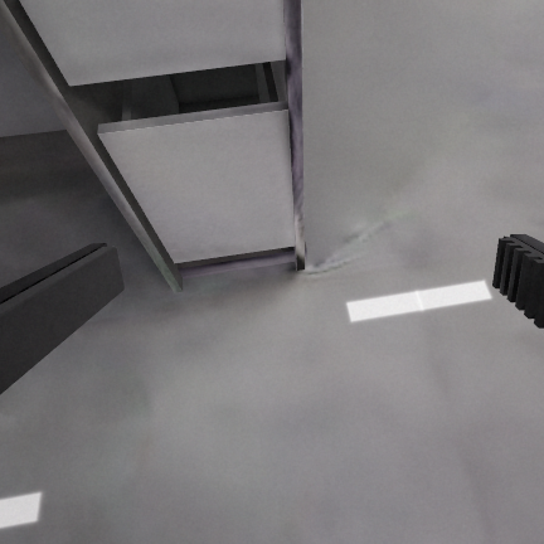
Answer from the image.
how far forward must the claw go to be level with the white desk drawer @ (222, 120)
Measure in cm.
35.6 centimetres
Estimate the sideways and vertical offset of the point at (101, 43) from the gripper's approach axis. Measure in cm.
Left 17.7 centimetres; up 9.6 centimetres
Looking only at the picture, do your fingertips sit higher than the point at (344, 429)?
Yes
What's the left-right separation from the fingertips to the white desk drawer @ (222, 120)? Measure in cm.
Left 9.8 centimetres
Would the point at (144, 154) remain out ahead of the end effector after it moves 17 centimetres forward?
Yes
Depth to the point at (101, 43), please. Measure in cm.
33.1 centimetres
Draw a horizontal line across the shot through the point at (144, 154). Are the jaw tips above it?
No
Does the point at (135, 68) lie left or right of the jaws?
Left
